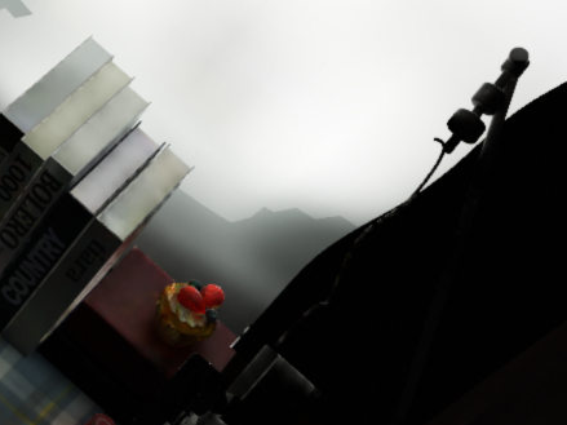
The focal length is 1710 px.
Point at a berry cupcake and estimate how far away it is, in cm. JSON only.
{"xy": [184, 322], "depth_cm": 172.4}
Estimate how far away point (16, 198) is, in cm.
165.2
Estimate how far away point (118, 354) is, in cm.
175.2
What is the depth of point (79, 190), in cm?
164.7
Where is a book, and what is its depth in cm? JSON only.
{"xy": [109, 83], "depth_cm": 171.2}
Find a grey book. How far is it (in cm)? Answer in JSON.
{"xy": [154, 185], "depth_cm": 169.6}
